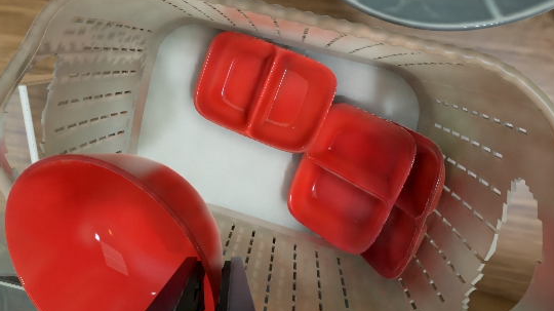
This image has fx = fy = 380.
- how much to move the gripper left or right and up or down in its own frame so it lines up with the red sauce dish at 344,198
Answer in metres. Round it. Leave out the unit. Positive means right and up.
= 0.08, 0.02
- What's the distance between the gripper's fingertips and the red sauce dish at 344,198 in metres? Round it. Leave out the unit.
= 0.15
